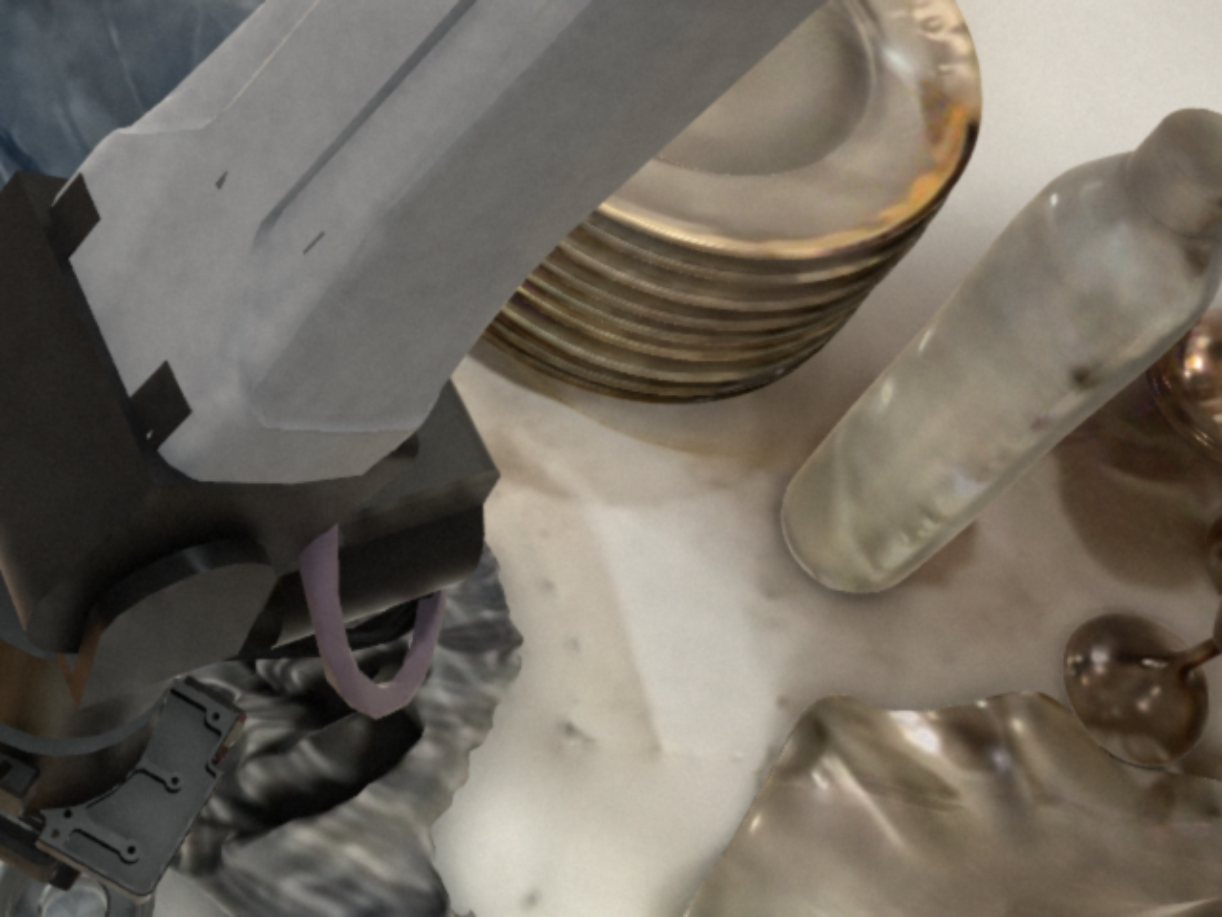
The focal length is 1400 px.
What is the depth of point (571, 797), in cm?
64.6
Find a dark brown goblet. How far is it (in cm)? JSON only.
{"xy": [1102, 681], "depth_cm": 73.4}
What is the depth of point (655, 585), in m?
0.711
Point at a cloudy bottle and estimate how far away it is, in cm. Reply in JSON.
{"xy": [858, 526], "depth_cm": 68.3}
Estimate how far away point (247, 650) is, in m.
0.371
